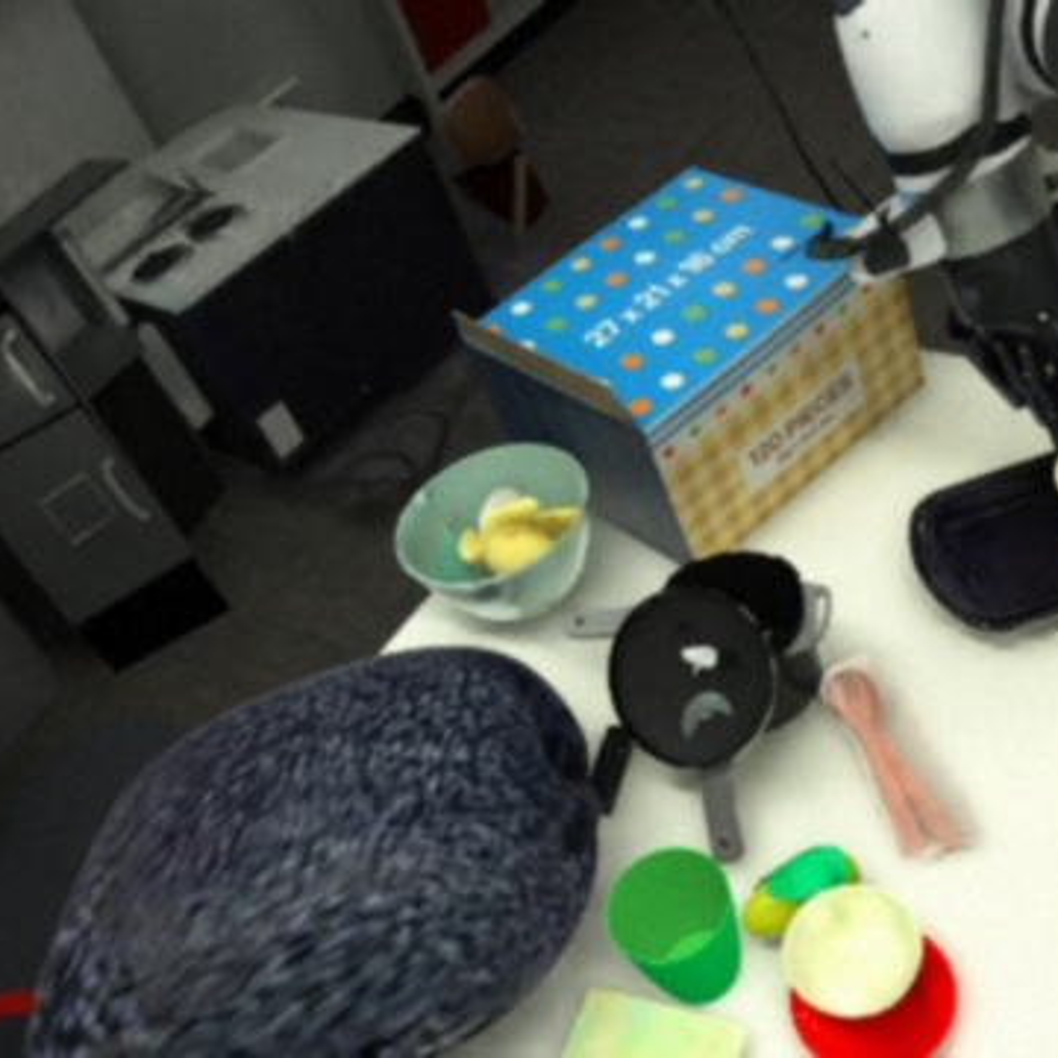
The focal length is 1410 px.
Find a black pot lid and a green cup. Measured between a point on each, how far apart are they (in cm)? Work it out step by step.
Black pot lid: at (680, 662), depth: about 95.9 cm
Green cup: at (683, 915), depth: about 90.0 cm
Gap in the image plane: about 15.6 cm
Depth gap = 95.9 - 90.0 = 5.9 cm
Straight-line distance = sqrt(gap in the image plane^2 + depth gap^2) = sqrt(15.6^2 + 5.9^2) = 16.7 cm
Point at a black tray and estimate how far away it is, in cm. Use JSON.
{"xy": [994, 562], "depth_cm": 105.7}
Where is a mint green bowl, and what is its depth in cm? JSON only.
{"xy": [448, 518], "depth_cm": 120.2}
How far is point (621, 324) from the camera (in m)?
1.138
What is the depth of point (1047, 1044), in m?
0.794
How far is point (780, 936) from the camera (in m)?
0.877
